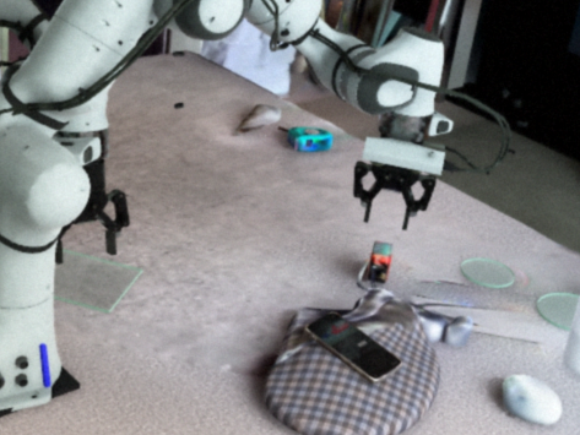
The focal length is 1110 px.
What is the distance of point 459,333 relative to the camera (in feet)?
6.035

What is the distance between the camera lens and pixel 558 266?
84.78 inches

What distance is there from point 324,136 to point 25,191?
118.4 cm

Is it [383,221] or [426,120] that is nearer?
[426,120]

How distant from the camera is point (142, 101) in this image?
2.619m

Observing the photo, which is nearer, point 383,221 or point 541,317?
point 541,317

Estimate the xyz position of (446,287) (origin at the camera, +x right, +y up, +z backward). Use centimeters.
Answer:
(28.5, -12.7, -202.2)

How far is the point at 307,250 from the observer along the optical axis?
6.813 ft

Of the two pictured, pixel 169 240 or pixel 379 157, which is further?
pixel 169 240

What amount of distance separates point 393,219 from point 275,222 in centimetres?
24.8

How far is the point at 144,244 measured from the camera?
6.622 feet

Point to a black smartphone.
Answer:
(351,353)

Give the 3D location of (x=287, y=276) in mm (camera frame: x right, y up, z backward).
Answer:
(-4, -105, -1982)

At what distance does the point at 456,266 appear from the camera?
2.098 metres

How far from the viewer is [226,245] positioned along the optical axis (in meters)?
2.052

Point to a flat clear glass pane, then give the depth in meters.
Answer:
(91, 287), 1.854 meters

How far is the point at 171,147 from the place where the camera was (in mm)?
2407

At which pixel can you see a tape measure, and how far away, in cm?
(378,257), 196.5 cm

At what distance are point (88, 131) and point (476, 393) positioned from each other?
72.6cm

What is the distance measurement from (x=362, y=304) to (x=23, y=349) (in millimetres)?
565
